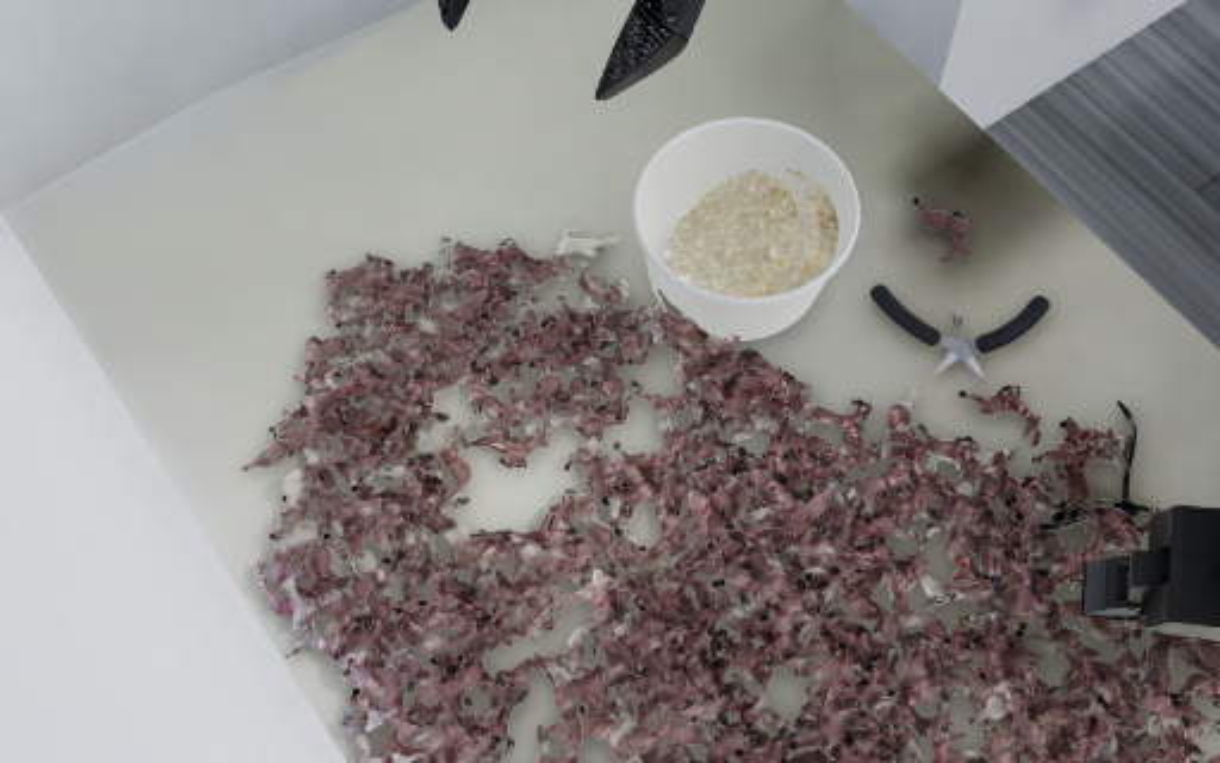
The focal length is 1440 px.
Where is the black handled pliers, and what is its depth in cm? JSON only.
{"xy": [1037, 311], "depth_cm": 95.2}
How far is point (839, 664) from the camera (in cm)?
83.2
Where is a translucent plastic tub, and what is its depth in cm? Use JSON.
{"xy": [794, 149], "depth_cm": 96.0}
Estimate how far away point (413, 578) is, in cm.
87.4
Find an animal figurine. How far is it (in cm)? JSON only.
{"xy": [1075, 470], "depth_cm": 89.0}
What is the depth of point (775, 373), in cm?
92.0
